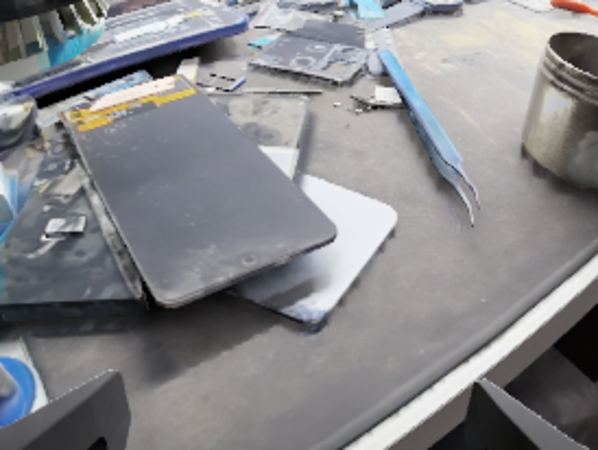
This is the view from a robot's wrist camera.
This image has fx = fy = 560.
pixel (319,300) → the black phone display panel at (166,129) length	12 cm
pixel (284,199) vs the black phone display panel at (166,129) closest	Pixel (284,199)
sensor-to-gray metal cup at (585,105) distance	22 cm
